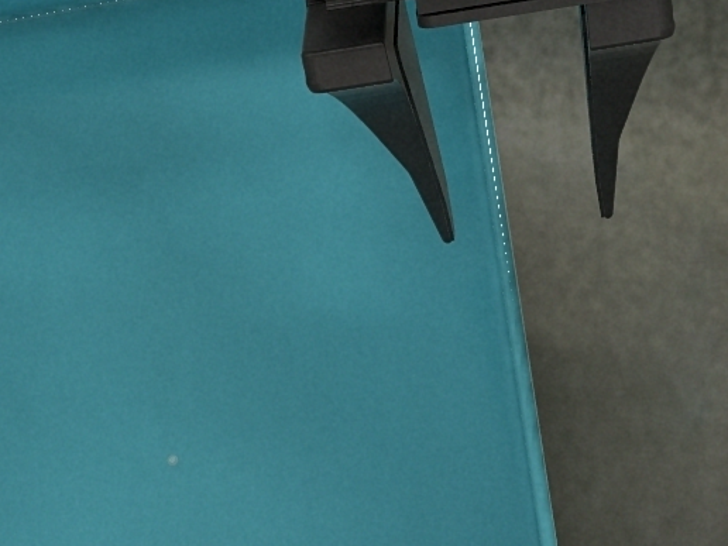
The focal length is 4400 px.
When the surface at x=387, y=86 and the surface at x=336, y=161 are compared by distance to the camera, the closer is the surface at x=387, y=86.
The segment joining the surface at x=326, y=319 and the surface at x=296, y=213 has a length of 0.03 m.
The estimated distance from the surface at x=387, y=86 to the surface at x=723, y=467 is 0.23 m.
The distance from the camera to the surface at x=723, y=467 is 1.26 m.
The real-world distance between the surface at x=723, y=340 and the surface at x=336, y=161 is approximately 0.13 m.
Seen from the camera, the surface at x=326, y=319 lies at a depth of 1.29 m.
